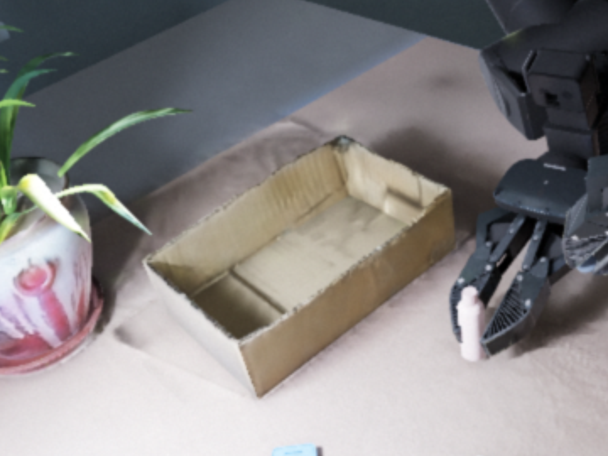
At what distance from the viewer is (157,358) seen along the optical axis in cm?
69.1

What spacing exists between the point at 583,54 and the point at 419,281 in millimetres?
252

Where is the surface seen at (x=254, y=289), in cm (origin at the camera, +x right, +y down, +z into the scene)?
(-5.1, 6.3, 73.6)

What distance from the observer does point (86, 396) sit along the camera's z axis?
67.0 centimetres

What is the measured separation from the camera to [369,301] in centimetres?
67.0

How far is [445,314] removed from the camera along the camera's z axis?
66.3cm

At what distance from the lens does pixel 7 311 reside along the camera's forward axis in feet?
2.135

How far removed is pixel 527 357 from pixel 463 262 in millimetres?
134

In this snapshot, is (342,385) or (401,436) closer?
(401,436)

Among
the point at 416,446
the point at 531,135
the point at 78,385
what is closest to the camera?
the point at 416,446

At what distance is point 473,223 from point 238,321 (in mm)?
261

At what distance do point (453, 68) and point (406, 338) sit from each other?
51.0cm

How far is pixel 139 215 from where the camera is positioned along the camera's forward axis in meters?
0.898

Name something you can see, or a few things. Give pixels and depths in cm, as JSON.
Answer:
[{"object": "brown cardboard box", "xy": [252, 262], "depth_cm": 77.3}]

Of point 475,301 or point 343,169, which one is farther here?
point 343,169

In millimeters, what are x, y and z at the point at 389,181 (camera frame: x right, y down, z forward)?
(87, -47, 760)

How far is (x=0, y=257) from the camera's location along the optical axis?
24.64 inches

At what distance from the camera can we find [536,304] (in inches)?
23.08
